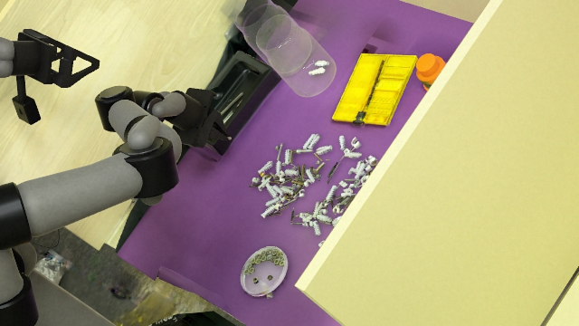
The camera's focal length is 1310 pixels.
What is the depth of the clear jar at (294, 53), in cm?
234.3
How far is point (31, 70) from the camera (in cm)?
214.0
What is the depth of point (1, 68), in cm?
211.3
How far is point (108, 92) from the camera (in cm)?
215.2
